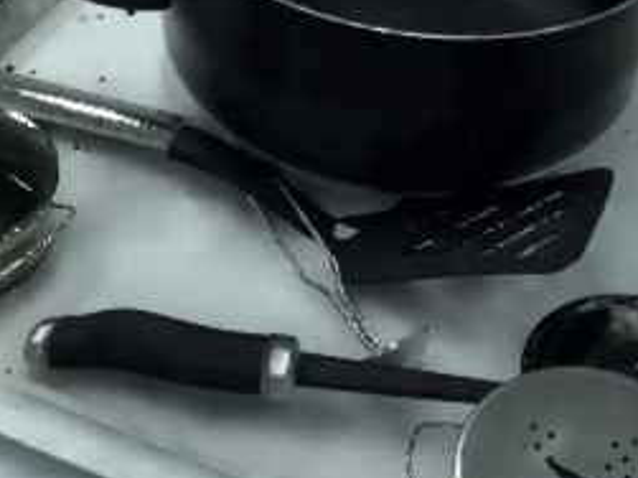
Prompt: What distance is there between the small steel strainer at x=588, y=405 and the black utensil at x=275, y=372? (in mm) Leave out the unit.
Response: 118

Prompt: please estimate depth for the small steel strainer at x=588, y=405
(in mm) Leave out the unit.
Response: 510

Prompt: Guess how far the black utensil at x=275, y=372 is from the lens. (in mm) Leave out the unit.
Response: 515

